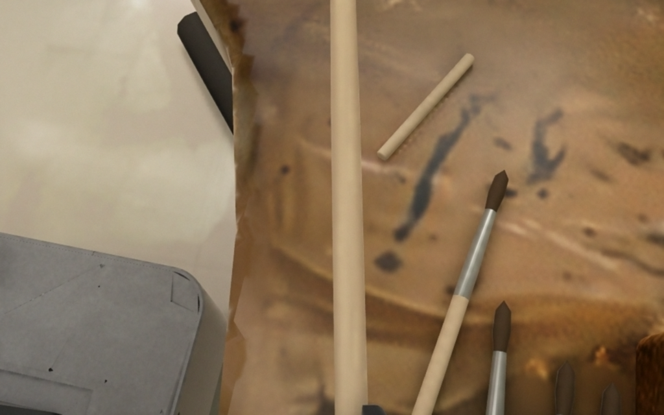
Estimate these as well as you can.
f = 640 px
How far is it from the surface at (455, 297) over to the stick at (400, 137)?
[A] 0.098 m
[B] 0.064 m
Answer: B
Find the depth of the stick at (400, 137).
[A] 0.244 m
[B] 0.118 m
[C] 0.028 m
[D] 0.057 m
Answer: A
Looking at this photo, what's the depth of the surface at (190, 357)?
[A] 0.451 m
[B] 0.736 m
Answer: B
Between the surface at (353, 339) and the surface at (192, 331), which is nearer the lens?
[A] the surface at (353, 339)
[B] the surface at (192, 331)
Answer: A
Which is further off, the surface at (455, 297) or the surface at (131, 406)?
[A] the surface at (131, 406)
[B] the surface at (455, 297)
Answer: A
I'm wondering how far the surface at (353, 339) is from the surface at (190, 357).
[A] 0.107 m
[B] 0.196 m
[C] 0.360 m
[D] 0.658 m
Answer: D
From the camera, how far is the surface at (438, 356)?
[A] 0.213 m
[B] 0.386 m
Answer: A
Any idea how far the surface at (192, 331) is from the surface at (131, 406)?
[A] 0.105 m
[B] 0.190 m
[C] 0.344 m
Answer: A
